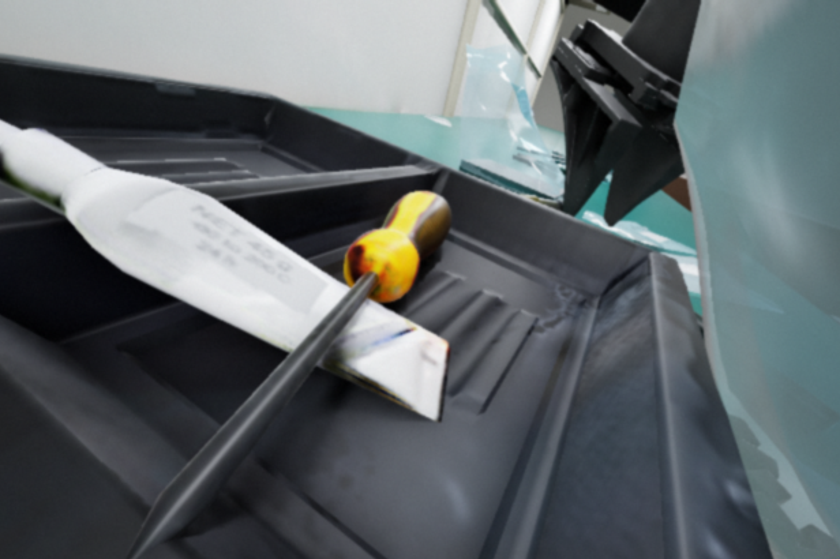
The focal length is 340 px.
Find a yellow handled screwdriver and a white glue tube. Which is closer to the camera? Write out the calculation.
Yellow handled screwdriver: at (398, 240), depth ~ 12.9 cm
White glue tube: at (262, 284), depth ~ 9.2 cm
Depths: 9.2 < 12.9
Answer: white glue tube
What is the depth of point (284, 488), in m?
0.075
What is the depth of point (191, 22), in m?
0.335
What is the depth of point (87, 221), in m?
0.078
